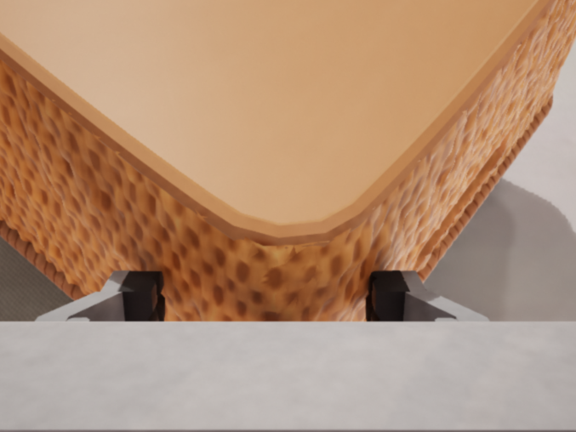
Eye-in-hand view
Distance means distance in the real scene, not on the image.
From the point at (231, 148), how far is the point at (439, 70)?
7.1 cm
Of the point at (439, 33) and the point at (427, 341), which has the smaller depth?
The point at (427, 341)
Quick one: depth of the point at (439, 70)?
18.0 cm
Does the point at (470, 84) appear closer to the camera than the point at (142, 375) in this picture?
Nope
